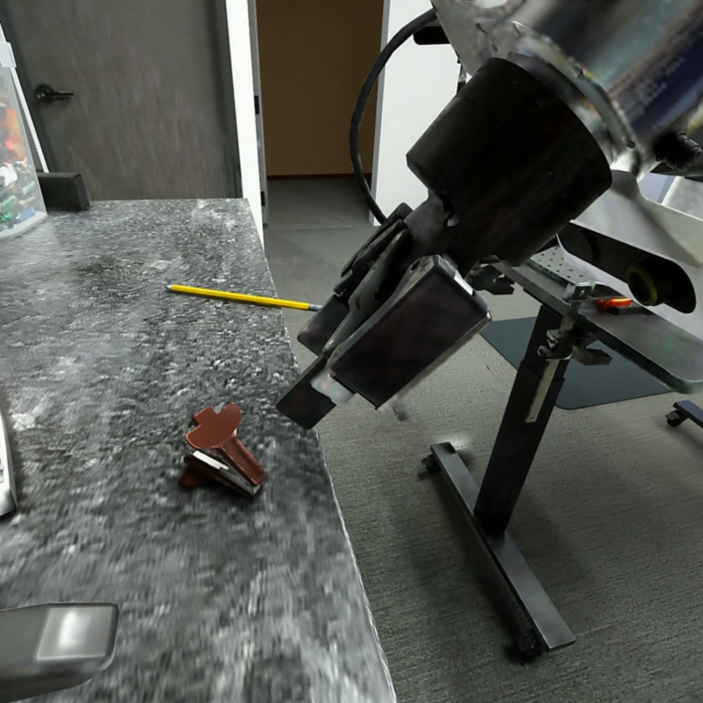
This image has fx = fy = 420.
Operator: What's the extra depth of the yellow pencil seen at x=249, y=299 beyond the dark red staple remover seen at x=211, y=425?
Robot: 21.5 centimeters.
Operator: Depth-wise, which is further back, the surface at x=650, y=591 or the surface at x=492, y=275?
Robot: The surface at x=650, y=591.
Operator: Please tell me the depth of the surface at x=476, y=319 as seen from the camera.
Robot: 14.9 centimeters.
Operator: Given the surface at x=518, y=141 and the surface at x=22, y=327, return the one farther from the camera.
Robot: The surface at x=22, y=327.
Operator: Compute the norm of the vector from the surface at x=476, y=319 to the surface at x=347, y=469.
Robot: 130.1 centimeters.
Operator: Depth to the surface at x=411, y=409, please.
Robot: 165.4 centimeters.
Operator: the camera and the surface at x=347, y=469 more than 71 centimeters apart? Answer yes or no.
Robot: Yes.
